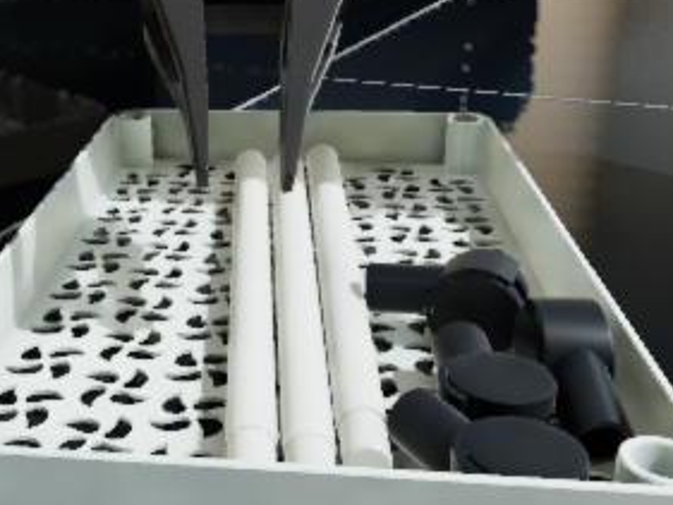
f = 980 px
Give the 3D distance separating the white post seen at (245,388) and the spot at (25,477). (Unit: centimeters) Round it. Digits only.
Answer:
7
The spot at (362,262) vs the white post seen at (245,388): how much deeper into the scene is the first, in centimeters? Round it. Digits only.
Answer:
13
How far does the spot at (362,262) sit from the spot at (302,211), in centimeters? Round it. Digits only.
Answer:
3
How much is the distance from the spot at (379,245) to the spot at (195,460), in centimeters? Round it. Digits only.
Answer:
22
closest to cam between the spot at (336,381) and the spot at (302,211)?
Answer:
spot at (336,381)
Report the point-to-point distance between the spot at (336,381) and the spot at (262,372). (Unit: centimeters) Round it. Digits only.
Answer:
2
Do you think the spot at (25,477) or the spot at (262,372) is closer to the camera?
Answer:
spot at (25,477)
